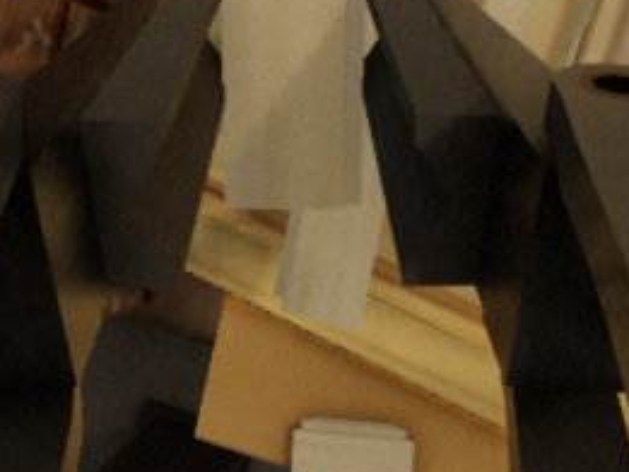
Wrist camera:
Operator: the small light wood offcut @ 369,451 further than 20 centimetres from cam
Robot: yep
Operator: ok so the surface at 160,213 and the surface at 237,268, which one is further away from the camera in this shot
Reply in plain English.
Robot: The surface at 237,268 is farther.
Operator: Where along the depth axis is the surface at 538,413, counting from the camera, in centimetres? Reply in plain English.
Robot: It's about 6 centimetres away.
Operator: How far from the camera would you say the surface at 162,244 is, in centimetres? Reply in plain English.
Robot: About 7 centimetres.
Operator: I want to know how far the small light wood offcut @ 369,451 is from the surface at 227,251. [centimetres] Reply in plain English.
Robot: I'd say 10 centimetres.
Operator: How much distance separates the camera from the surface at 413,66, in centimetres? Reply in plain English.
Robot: Its depth is about 7 centimetres.
